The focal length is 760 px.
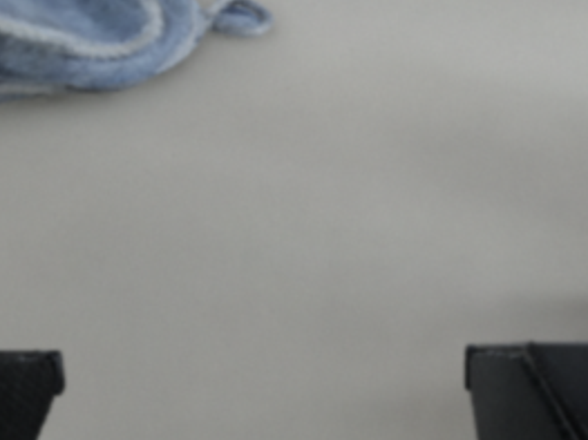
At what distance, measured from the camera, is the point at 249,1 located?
1.750ft

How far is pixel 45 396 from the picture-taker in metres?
0.095

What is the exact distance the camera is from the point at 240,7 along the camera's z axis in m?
0.540

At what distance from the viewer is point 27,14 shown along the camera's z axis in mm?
408

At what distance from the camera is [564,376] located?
57mm

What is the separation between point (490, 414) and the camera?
77mm

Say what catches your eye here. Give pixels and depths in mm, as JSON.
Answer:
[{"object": "light blue cloth", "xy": [128, 5], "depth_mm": 466}]

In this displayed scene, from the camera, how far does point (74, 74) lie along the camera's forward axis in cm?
43.3

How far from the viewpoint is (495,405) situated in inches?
2.94
